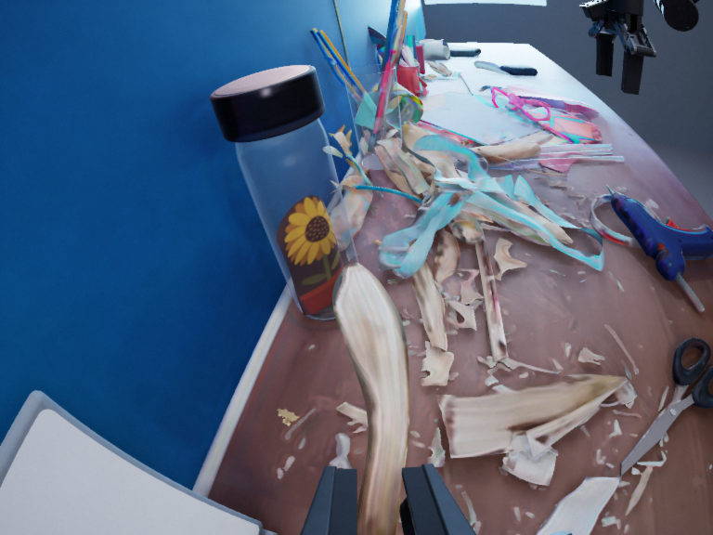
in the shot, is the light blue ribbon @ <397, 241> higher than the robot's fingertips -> Yes.
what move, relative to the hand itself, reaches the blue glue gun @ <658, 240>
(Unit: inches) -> The move is 11.1 in to the right, 4.6 in up and 5.4 in forward.
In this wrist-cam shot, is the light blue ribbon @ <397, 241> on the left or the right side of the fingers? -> It's right for the light blue ribbon @ <397, 241>.
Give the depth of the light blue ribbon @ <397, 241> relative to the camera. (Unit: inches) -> About 12.4 in from the camera.
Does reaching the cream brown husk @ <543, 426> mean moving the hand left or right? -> I'd say right.
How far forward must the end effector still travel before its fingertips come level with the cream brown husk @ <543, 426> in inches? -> About 2.6 in, forward only.
